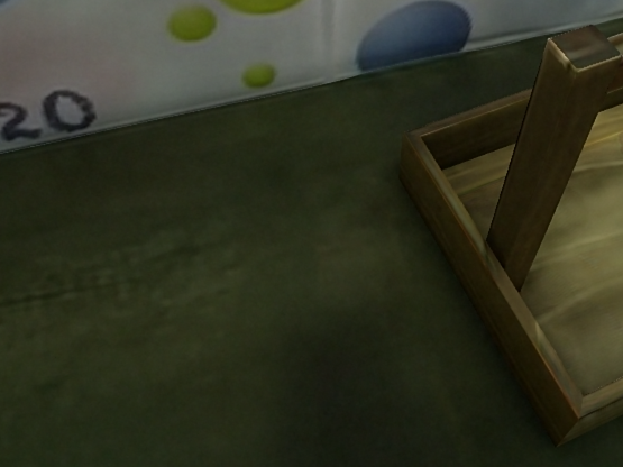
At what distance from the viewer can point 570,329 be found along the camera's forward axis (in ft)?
1.026

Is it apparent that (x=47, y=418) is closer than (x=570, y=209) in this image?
Yes

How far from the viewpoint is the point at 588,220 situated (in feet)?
1.121

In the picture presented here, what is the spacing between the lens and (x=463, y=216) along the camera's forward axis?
0.306 m

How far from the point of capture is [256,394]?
312 millimetres

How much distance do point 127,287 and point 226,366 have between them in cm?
6.5

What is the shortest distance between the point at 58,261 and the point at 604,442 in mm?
266

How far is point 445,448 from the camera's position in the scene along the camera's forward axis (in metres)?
0.294

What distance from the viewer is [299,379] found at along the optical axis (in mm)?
314

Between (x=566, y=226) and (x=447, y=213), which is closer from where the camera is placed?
(x=447, y=213)

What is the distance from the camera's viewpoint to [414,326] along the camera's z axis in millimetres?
323

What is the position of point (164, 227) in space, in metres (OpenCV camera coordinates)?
(-0.074, -0.004, 0.360)

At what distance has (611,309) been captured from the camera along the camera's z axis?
0.316 metres

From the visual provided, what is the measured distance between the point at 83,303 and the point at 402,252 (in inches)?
6.08

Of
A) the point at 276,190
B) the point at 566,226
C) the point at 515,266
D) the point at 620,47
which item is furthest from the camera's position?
the point at 276,190

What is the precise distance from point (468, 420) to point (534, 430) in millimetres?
28

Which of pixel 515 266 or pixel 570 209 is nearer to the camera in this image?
pixel 515 266

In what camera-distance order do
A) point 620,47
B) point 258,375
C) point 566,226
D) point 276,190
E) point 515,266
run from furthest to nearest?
1. point 276,190
2. point 566,226
3. point 258,375
4. point 515,266
5. point 620,47

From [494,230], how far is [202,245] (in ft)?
0.480

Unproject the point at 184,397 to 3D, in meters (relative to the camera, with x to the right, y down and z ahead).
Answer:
(-0.055, 0.071, 0.313)

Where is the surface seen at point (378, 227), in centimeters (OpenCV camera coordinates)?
(3.4, -0.3, 35.2)

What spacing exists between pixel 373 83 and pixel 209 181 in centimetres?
11.3

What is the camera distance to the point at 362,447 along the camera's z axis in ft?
0.974
